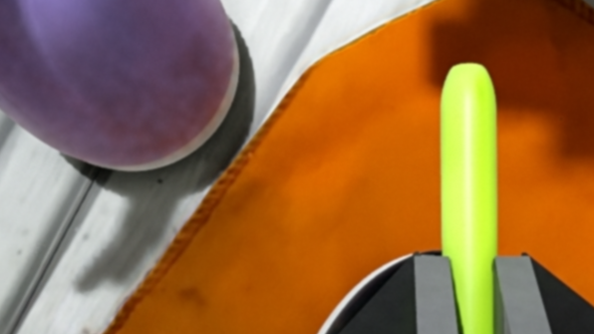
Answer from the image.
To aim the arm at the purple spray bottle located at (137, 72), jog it 3.5in left and 0.4in up.
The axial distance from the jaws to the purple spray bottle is 4.6in.
